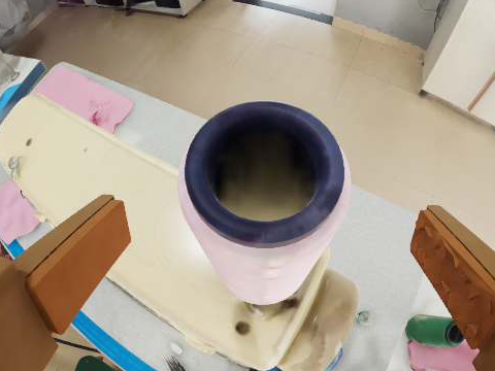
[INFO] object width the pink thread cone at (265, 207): 34 mm.
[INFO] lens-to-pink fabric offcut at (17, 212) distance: 372 mm.
